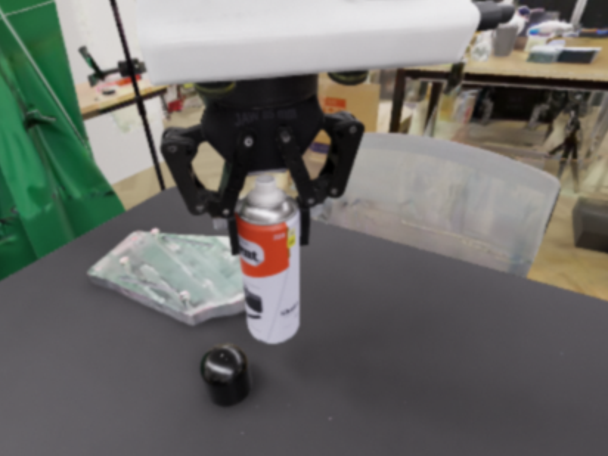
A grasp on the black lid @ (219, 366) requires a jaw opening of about 5.0 centimeters.
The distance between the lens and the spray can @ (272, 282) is 31.3 centimeters.
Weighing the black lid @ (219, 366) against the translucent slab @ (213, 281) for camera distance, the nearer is the black lid.
